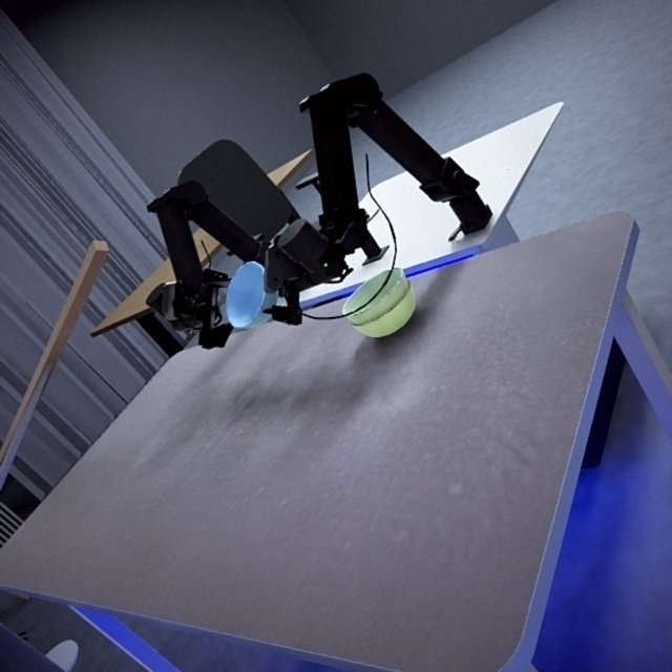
<question>Which is further off, the green bowl at pixel (402, 314) or the spot at (234, 250)?</question>
<answer>The spot at (234, 250) lies farther out.</answer>
<question>For this image, is the spot at (638, 523) less than 2.1 meters away from the camera?</question>
<answer>yes</answer>
<question>What's the additional depth of the spot at (586, 641) compared with the spot at (240, 632)? (in m) Roughly is fine.</question>
<answer>Roughly 0.5 meters farther from the camera.</answer>
<question>If I'm looking through this camera, how far away is the spot at (180, 437)? (in m) Roughly is fine.</question>
<answer>Depth: 1.4 meters.</answer>
